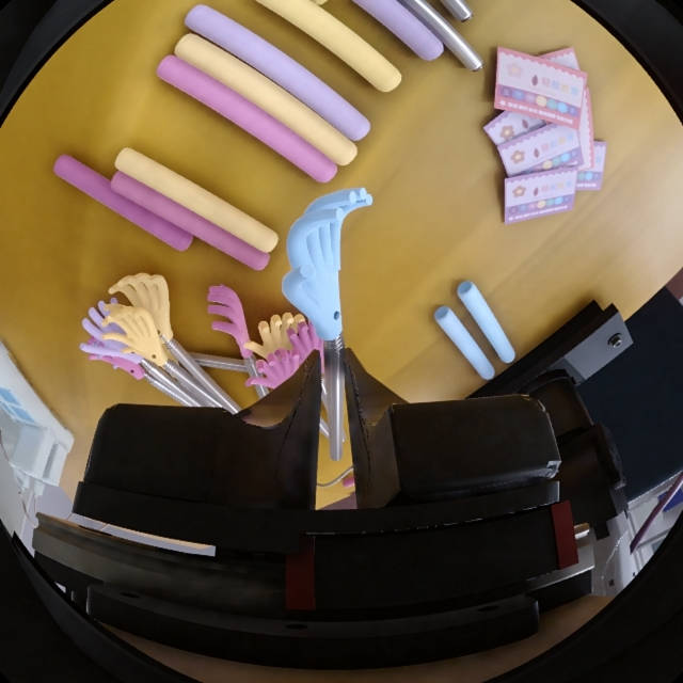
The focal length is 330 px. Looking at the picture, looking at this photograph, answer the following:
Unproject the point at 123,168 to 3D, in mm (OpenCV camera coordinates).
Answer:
(-112, -89, 125)

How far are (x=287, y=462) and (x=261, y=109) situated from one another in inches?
5.70

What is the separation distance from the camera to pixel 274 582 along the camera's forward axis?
0.029 meters

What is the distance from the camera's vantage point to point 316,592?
2.5 centimetres

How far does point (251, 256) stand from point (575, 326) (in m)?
0.265

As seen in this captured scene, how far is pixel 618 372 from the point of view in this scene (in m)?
0.559

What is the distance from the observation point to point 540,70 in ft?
0.333

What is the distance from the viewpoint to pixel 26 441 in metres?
0.268

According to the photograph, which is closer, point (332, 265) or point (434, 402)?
point (434, 402)

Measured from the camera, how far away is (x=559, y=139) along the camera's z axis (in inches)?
5.04

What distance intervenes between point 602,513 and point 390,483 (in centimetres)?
22.7

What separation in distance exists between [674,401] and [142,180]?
0.865 metres

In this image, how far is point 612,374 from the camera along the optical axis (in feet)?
1.879

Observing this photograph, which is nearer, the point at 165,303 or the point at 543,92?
the point at 543,92

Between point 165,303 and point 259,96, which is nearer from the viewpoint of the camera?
point 259,96

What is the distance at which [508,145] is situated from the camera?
136 mm

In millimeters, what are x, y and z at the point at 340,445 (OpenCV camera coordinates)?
(0, 70, 212)
